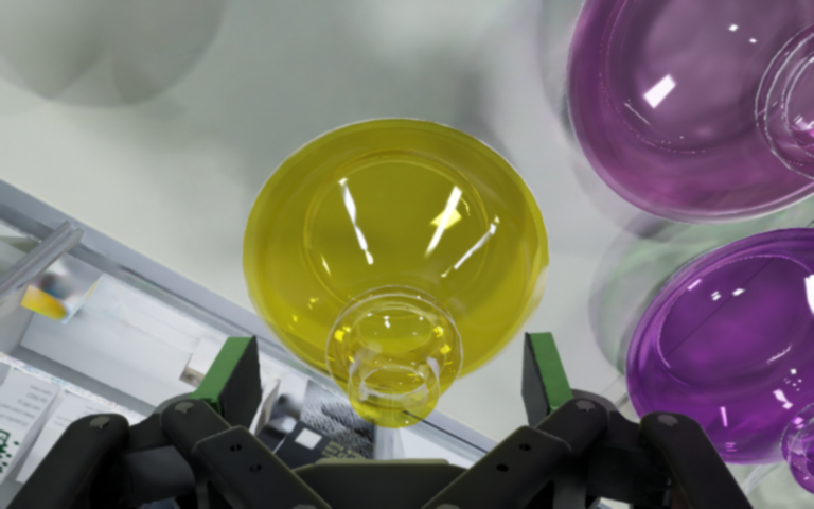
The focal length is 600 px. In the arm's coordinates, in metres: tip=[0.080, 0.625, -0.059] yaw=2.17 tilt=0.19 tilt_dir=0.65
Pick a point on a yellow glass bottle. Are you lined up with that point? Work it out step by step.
Yellow glass bottle: pixel (412, 285)
Spot straight below the gripper: (391, 334)
Offset right in the image ≈ 0.008 m
Offset up in the image ≈ 0.005 m
Image right, in the arm's axes = (cos(yaw), sin(yaw)) = (cos(2.17), sin(2.17)) = (-0.564, 0.826)
Image up, in the arm's axes = (-sin(yaw), cos(yaw)) = (-0.826, -0.564)
Move = offset right · image right + offset up · image up = 0.008 · (-0.564, 0.826) + 0.005 · (-0.826, -0.564) = (-0.009, 0.004) m
New position = tip + move = (0.080, 0.625) + (-0.009, 0.004) = (0.071, 0.629) m
Distance to move = √((-0.009)² + 0.004²) = 0.010 m
Lined up (within 0.02 m)? 0.010 < 0.02, so yes
